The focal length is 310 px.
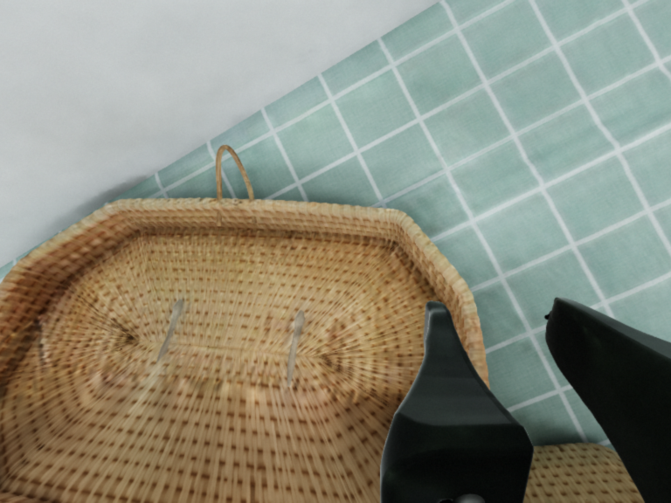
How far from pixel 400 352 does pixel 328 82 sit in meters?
0.182

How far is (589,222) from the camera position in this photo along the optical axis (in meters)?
0.174

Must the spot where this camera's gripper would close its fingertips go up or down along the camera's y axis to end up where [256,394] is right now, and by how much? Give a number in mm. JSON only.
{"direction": "down", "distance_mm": 48}

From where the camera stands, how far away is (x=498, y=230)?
0.188m

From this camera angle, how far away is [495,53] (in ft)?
0.619

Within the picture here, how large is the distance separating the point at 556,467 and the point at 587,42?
0.252 m

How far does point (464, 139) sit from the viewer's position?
19.3cm

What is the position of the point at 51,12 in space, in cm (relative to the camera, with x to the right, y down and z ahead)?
(-10.4, -8.8, 12.5)

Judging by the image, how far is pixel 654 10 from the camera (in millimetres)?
167

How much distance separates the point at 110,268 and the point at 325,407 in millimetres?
172

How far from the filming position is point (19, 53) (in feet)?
0.440

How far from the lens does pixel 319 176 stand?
216 mm

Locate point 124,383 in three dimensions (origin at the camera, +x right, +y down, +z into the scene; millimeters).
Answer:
(-115, 73, 183)

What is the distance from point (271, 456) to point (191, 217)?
0.489 feet

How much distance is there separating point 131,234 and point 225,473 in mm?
168

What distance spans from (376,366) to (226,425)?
8.0 cm

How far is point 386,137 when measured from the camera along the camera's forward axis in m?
0.206

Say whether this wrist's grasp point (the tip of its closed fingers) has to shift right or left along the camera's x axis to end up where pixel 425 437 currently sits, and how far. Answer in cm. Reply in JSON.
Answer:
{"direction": "left", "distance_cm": 4.9}

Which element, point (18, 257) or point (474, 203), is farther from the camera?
point (18, 257)

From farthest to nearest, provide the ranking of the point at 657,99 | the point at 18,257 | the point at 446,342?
the point at 18,257 > the point at 657,99 > the point at 446,342

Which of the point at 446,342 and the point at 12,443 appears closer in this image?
the point at 446,342

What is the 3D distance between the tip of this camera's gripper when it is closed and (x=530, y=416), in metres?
0.118

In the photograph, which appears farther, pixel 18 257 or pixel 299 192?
pixel 18 257

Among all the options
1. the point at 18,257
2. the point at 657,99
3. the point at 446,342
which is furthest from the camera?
the point at 18,257

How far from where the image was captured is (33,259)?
20.7cm

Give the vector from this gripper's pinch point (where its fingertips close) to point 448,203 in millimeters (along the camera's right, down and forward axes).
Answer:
(12, -58, 80)

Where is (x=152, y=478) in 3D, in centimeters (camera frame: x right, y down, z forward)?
(-8.6, 10.9, 15.7)
